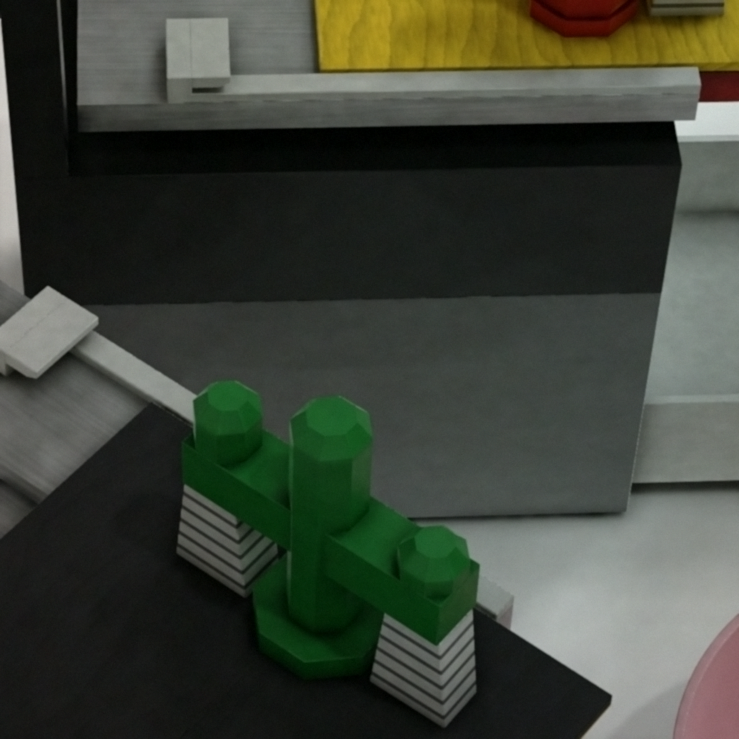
The cactus at (417, 569) and point (595, 359) are 25 centimetres apart.
The support at (450, 667) and point (51, 126) are 21 centimetres apart.
Point (43, 499) and point (466, 72) are 17 centimetres apart.
